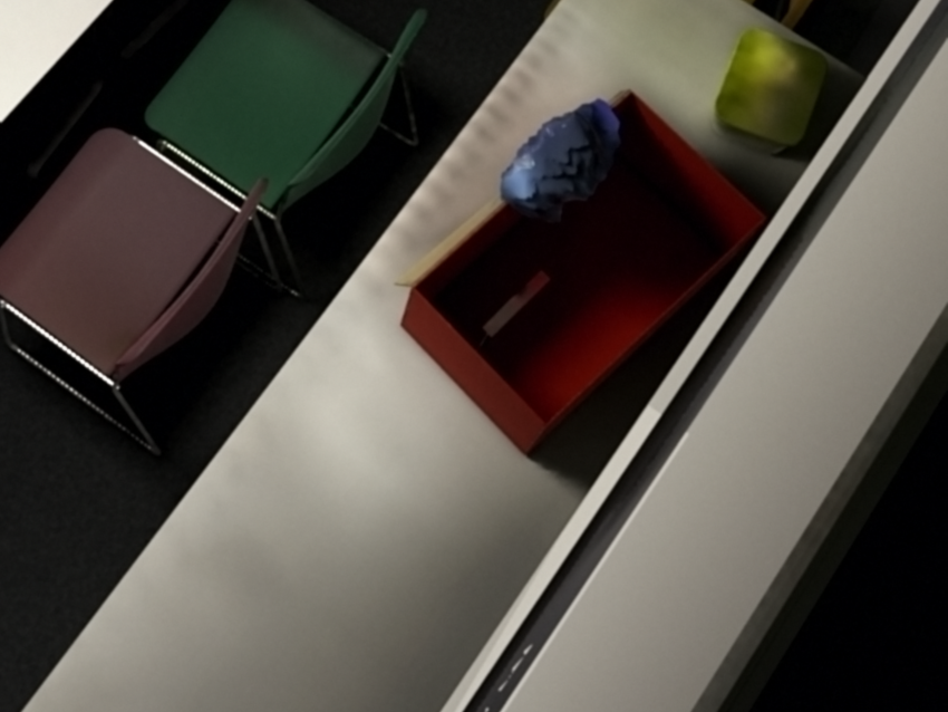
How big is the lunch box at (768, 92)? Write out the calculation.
Physical size ≈ 19.2 cm
Edge pixels: (749, 146), (788, 40)
Size in pixels = √((788 - 749)² + (146 - 40)²) = 113 px
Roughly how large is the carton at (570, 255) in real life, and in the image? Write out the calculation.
Physical size ≈ 53.4 cm
Edge pixels: (447, 373), (688, 143)
Size in pixels = √((688 - 447)² + (373 - 143)²) = 333 px
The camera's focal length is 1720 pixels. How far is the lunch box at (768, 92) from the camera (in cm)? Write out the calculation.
Depth = focal length · physical size / size in pixels = 1720 · 19.2 / 113 = 292.2 cm
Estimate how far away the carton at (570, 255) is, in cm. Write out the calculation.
Depth = focal length · physical size / size in pixels = 1720 · 53.4 / 333 = 275.8 cm
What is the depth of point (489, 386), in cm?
267.5
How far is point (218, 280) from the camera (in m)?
3.475
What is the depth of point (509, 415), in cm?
269.4
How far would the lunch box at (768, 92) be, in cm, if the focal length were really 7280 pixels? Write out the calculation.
Depth = focal length · physical size / size in pixels = 7280 · 19.2 / 113 = 1237.0 cm
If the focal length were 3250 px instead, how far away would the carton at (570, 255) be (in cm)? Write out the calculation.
Depth = focal length · physical size / size in pixels = 3250 · 53.4 / 333 = 521.2 cm
